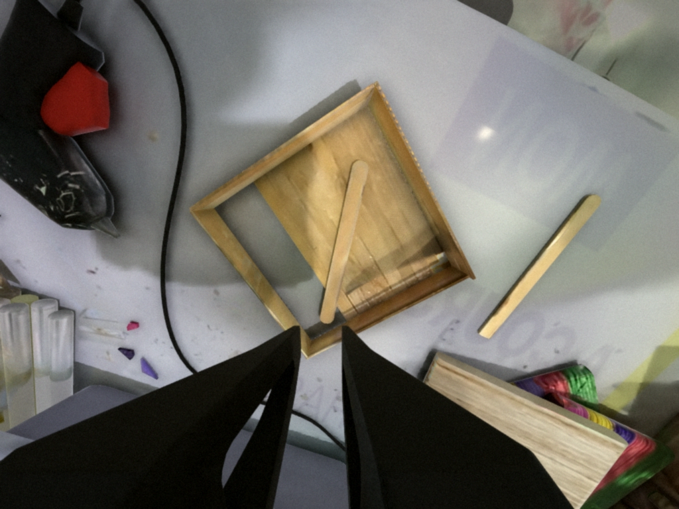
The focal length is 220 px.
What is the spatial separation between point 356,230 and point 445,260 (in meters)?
0.058

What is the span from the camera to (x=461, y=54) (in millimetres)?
109

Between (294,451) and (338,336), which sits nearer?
(338,336)

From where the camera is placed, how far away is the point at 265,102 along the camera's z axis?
116mm

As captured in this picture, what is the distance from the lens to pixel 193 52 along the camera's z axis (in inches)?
4.37

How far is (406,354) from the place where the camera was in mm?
159

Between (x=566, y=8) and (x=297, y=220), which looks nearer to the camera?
(x=297, y=220)

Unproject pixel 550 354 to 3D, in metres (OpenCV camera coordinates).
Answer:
(0.147, 0.070, 0.156)

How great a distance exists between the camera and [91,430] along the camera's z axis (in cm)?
3.0

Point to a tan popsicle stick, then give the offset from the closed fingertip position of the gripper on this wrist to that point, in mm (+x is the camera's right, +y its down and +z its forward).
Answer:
(333,293), offset (4, -13, 42)

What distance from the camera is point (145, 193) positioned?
0.131 metres

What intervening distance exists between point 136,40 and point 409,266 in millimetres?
184

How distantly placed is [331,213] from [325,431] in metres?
0.172

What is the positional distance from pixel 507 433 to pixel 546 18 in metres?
1.122

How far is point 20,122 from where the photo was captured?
105 mm

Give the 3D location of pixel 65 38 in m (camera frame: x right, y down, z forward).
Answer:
(-0.118, -0.093, 0.096)

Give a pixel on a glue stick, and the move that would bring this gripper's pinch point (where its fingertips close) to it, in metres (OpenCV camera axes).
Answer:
(21, 342), offset (-0.195, 0.019, 0.043)

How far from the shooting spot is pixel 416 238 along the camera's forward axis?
0.133 meters

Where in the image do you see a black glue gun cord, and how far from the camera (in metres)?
(171, 334), 0.156 metres

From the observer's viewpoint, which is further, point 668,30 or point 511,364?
point 668,30
